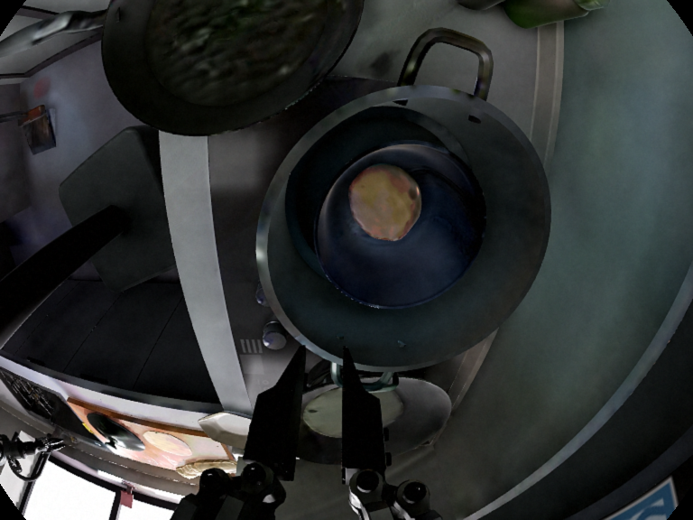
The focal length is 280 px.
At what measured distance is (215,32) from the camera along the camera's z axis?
23.8 cm

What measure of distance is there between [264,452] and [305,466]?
2.641 ft

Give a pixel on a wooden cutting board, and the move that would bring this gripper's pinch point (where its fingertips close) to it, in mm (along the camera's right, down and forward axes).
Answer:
(159, 458), offset (-710, 721, 610)

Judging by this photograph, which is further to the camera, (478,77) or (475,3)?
(475,3)

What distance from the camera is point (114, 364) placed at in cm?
72.3

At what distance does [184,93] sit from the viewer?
27.7 centimetres

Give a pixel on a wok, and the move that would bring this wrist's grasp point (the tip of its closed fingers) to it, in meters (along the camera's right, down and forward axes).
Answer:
[342,23], offset (0.005, -0.309, 0.120)

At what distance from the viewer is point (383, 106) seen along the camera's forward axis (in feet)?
0.885

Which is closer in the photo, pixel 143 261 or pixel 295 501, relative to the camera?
pixel 295 501

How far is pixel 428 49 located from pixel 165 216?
1.040 m

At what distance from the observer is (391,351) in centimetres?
27.9

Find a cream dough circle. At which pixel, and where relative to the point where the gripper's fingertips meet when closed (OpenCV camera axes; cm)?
(152, 436), offset (-61.4, 52.8, 51.5)

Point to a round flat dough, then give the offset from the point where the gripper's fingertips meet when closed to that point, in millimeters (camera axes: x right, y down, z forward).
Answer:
[397, 204], offset (66, -101, 176)

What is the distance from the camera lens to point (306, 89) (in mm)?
259

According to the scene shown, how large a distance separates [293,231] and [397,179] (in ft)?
0.437

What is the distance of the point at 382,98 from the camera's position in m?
0.152

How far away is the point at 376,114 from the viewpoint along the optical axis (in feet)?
0.917

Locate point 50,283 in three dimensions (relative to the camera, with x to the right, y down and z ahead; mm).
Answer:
(-824, 64, 479)

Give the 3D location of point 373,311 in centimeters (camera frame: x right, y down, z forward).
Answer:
(3.2, 6.2, 33.7)

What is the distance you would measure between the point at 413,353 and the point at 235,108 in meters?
0.347

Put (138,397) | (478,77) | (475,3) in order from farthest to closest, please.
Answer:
(138,397) → (475,3) → (478,77)
